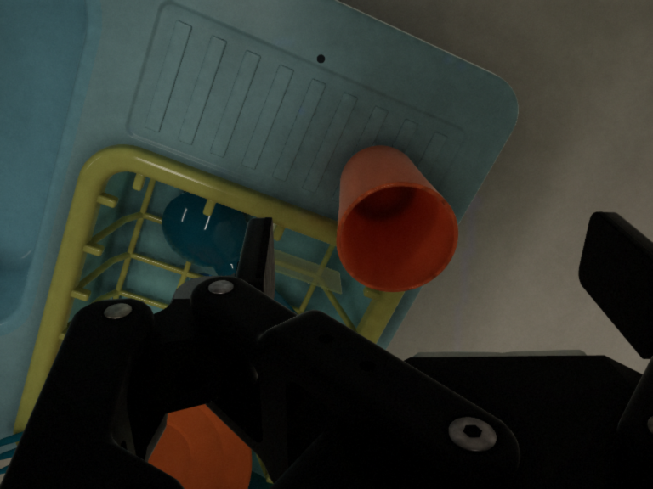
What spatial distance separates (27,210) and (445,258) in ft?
0.72

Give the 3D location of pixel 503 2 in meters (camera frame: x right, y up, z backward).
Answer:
(0.090, 0.123, -0.298)

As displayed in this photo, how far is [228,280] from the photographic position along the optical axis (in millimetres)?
115

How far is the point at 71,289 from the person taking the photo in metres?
0.26

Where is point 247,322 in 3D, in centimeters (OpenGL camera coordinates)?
(-1.4, -1.4, -10.2)

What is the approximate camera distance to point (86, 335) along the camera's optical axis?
3.93 inches

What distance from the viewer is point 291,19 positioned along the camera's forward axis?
217 mm

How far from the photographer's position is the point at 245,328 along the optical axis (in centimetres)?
10.0

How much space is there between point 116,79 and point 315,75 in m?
0.08

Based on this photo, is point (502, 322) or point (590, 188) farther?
point (502, 322)

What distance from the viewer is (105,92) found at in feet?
0.74

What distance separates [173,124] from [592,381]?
7.42 inches

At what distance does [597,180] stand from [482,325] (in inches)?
4.54

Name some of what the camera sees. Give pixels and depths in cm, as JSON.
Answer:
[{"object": "yellow dish rack", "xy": [95, 188], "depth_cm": 23.7}, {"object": "orange cup", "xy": [388, 244], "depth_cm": 23.0}]

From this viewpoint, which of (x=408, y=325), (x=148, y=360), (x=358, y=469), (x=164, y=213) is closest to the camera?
(x=358, y=469)

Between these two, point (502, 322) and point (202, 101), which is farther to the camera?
point (502, 322)

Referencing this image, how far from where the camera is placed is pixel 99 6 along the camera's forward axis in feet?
0.70

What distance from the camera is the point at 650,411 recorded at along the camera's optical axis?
0.08m
